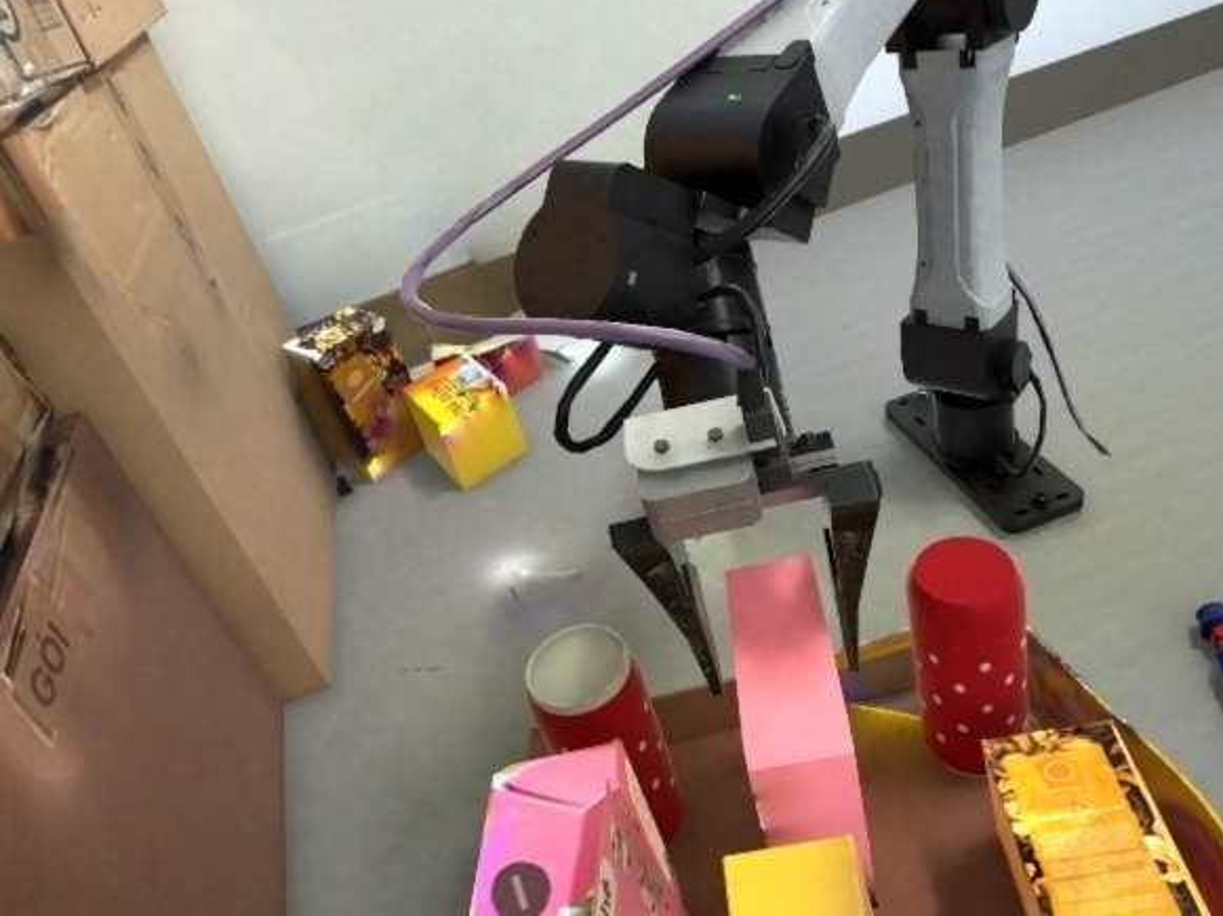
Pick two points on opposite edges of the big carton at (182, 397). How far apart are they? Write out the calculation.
Physical span ≈ 44.7 cm
Endpoints: (29, 95), (328, 686)
Apparent span = √((328 − 29)² + (686 − 95)²) = 662 px
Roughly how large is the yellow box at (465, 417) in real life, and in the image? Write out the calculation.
Physical span ≈ 12.4 cm
Endpoints: (438, 368), (496, 471)
Apparent span = √((496 − 438)² + (471 − 368)²) = 118 px
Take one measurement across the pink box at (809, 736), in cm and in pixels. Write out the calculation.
Physical span ≈ 4.5 cm
Endpoints: (743, 749), (850, 729)
Apparent span = √((850 − 743)² + (749 − 729)²) = 109 px
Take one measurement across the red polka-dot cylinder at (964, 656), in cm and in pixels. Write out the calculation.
Physical span ≈ 5.6 cm
Endpoints: (913, 660), (1027, 652)
Apparent span = √((1027 − 913)² + (660 − 652)²) = 114 px
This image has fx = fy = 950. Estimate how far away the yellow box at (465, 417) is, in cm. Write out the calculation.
Depth = focal length × physical span ÷ apparent span = 950 × 12.4 ÷ 118 = 99.8 cm
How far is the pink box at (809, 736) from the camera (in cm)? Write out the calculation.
Depth = focal length × physical span ÷ apparent span = 950 × 4.5 ÷ 109 = 39.2 cm
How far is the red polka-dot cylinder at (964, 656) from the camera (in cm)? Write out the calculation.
Depth = focal length × physical span ÷ apparent span = 950 × 5.6 ÷ 114 = 46.7 cm
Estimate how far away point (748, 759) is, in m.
0.394
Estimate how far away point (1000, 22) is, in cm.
56.8
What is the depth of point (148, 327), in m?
0.614
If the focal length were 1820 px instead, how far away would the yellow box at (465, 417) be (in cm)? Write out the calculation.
Depth = focal length × physical span ÷ apparent span = 1820 × 12.4 ÷ 118 = 191.3 cm
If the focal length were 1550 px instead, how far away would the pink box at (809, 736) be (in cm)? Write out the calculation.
Depth = focal length × physical span ÷ apparent span = 1550 × 4.5 ÷ 109 = 64.0 cm
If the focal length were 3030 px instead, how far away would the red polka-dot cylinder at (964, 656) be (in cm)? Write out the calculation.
Depth = focal length × physical span ÷ apparent span = 3030 × 5.6 ÷ 114 = 148.8 cm
